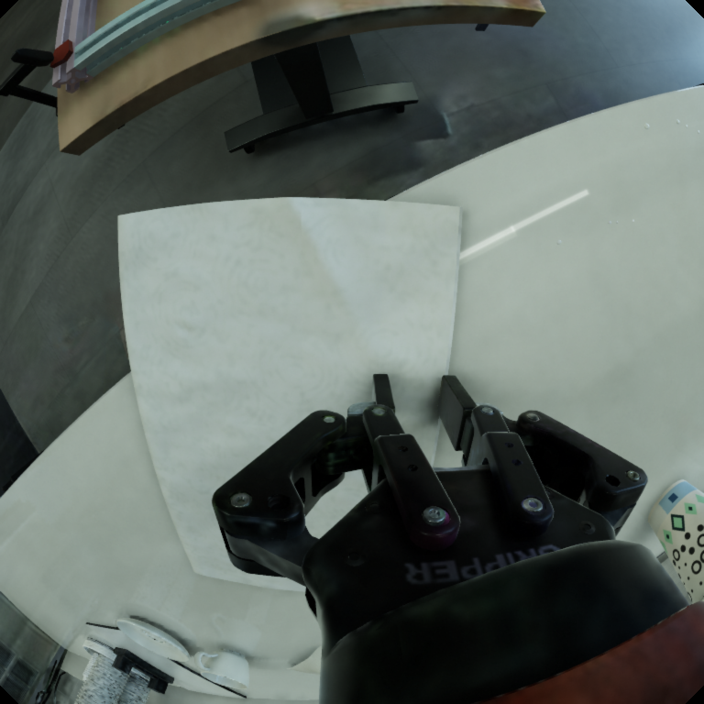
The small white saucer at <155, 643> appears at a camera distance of three hundred twelve millimetres.
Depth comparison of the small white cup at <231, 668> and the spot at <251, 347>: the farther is the small white cup at <231, 668>.
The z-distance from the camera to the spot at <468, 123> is eight hundred thirty-one millimetres.
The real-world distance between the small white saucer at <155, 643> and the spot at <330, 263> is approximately five hundred ninety-eight millimetres.
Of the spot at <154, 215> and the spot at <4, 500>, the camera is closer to the spot at <154, 215>.
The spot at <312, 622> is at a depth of two hundred fifty-one millimetres.
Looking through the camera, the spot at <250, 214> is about one hundred forty-four millimetres away.
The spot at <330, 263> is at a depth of one hundred forty-eight millimetres.
